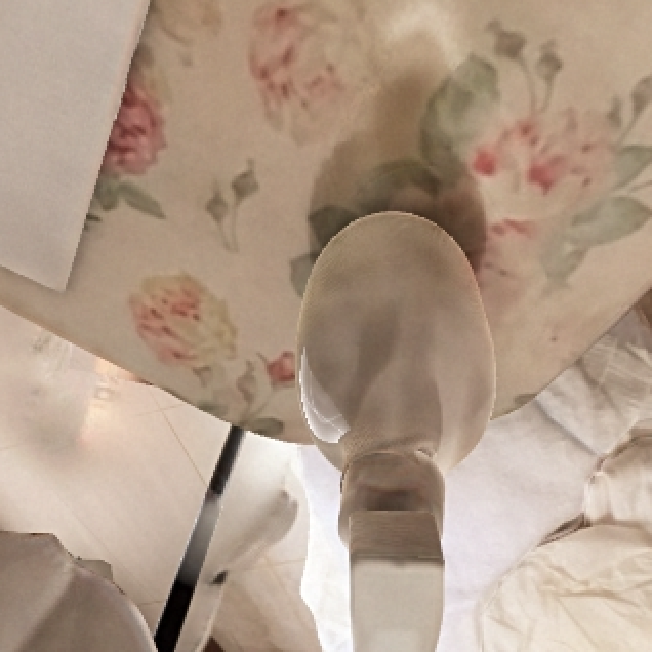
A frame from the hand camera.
Question: Is the ironing board at (497, 39) at a shallower depth than pixel (347, 306)?
Answer: no

Question: Give me the range from the camera to pixel (29, 11). (Unit: metres)
Answer: approx. 0.302m

Question: How far off is pixel (19, 638) from whoever took this picture? (Unit: metres)
Answer: approx. 0.301m

